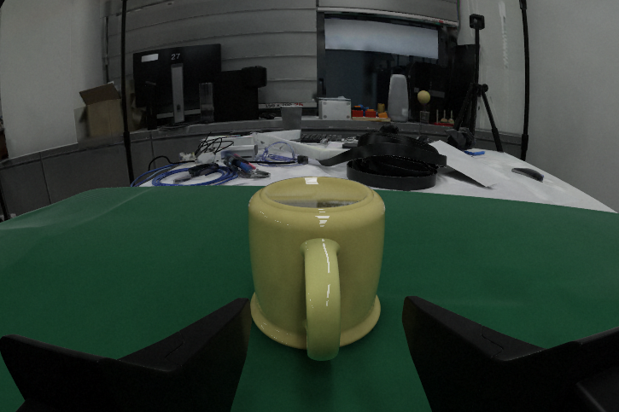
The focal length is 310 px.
**Estimate the left/right move needed to align the gripper with the yellow mug located at (x=314, y=310). (in centimeters)**
It comes to 0.4 centimeters left.

**how much distance between gripper fingers and the surface at (x=430, y=258)
(in centimeters)**
The fingertips are 21.3 centimeters from the surface at (x=430, y=258).

**How far is the fingertip position from the surface at (x=399, y=384) (centimeters)?**
That's about 8.8 centimeters.

**tool tip to the surface at (x=592, y=314), distance please
(in centimeters)**
25.5 centimeters from the fingertips.

